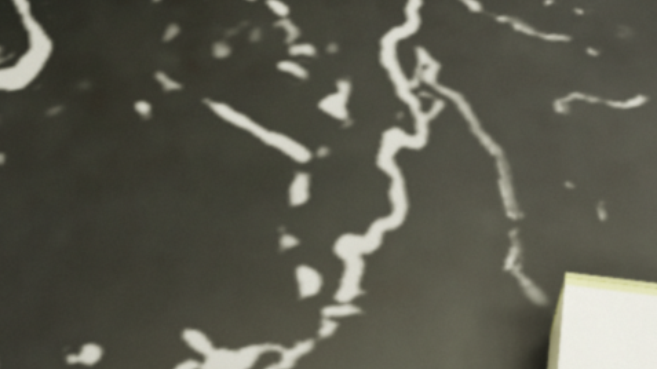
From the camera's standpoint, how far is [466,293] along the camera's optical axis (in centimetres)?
17.9

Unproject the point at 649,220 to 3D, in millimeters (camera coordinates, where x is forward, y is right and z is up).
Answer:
(182, 46, -5)

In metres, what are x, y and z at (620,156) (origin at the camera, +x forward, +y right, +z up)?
(0.187, 0.043, 0.004)

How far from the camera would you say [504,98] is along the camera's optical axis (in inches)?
7.58

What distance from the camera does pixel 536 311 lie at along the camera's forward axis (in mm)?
177

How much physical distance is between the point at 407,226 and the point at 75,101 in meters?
0.055

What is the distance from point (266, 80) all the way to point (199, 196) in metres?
0.022

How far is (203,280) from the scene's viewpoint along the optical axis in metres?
0.182

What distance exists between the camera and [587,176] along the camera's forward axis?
0.186m

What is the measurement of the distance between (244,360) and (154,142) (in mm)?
38

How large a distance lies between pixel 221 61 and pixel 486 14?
4.2 centimetres

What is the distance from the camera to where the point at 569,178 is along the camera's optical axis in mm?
186

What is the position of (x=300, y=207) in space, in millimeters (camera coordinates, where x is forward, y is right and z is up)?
(186, -4, -3)

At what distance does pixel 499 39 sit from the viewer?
197 mm

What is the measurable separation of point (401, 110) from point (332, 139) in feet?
0.038

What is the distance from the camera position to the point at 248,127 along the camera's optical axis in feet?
0.633

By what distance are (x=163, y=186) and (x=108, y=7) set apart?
0.034 metres

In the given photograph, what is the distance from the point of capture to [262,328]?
178mm
